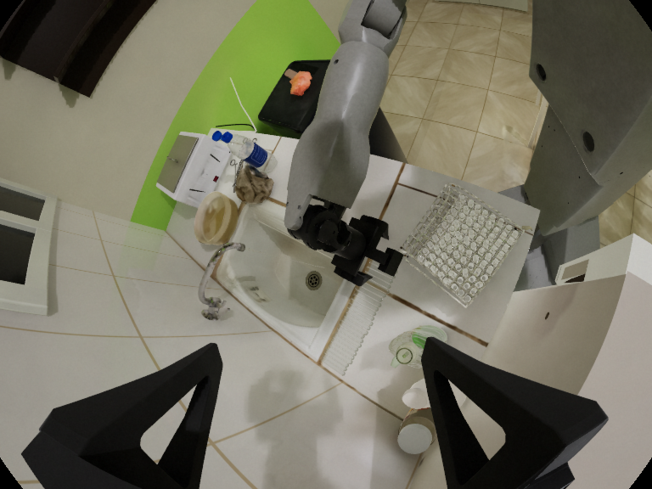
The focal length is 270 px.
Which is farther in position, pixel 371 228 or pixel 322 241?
pixel 371 228

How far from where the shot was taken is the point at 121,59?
65.5 centimetres

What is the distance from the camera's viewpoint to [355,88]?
1.164ft

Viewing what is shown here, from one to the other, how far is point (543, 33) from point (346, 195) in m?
0.371

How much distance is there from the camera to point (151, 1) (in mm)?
593

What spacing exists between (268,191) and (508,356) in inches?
29.83

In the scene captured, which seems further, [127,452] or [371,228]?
[371,228]

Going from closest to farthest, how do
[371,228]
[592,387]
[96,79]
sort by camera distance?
[592,387], [371,228], [96,79]

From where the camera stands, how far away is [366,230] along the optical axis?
50.3cm

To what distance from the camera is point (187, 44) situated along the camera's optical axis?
2.741ft

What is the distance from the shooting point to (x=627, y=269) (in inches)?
3.32

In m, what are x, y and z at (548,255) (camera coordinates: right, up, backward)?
(0.976, -0.046, -0.891)

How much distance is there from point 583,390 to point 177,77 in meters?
1.389

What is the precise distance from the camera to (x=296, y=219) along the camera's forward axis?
384mm

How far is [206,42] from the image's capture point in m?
0.898

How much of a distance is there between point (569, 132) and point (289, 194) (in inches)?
16.48

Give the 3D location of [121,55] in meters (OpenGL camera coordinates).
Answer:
(-0.802, 0.742, -0.647)
